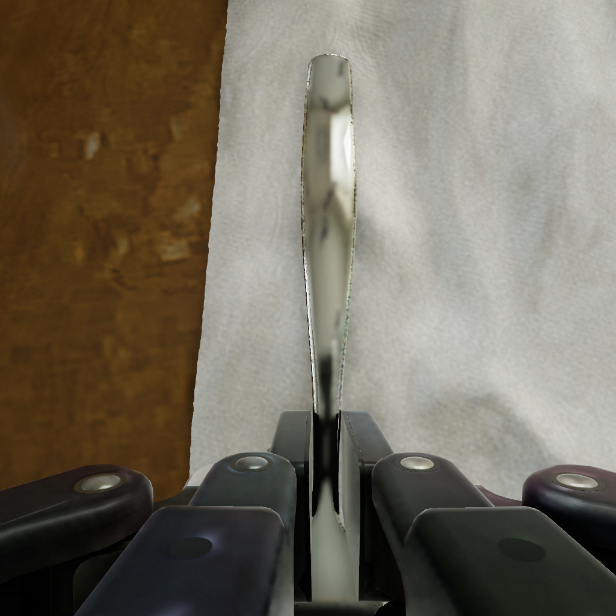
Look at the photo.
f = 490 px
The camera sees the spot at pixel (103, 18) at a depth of 18.8 cm.
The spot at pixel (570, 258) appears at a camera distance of 15.7 cm.
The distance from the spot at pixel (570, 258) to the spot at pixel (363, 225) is 6.8 cm.
